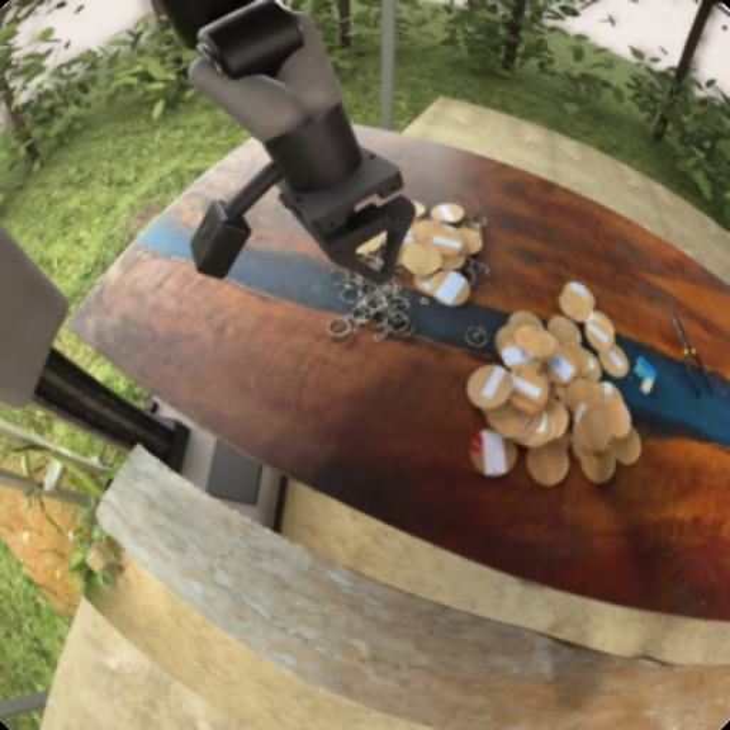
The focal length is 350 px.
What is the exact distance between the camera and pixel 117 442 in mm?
614

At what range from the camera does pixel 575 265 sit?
45.0 cm

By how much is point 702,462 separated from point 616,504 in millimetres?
181

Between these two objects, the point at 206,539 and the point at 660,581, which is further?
the point at 206,539

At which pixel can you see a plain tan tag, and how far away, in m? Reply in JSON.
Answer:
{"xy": [545, 456], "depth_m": 0.324}

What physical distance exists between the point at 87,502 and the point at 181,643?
32.05 inches

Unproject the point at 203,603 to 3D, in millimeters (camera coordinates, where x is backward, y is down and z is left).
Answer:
(-485, 432, 293)

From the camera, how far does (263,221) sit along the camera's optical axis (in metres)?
0.491

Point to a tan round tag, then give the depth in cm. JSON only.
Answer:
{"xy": [496, 387], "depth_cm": 34.5}

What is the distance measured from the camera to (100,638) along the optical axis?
2.416 ft

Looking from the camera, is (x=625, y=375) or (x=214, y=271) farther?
(x=625, y=375)

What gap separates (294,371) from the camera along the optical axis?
14.84 inches

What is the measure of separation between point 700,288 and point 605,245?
0.248 meters

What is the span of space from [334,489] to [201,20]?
1.286 feet

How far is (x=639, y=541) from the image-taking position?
10.87 inches

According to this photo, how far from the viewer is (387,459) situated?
333 mm

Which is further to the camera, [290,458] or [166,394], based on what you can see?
[166,394]

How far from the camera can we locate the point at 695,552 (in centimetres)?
25.6

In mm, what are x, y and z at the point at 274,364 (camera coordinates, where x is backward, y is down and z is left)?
(-381, -1, 101)
